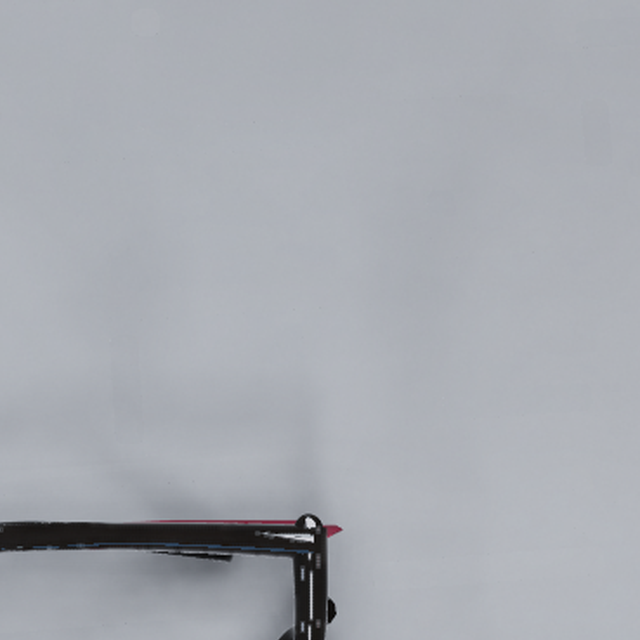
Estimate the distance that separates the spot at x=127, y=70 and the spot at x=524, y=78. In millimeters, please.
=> approximately 79 mm
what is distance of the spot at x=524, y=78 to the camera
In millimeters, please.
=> approximately 179 mm
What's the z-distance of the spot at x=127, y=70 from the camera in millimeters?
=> approximately 176 mm
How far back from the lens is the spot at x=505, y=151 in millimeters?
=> approximately 176 mm
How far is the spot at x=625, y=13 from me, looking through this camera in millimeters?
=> approximately 181 mm
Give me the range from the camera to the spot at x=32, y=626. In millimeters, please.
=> approximately 161 mm
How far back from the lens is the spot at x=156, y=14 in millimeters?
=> approximately 178 mm
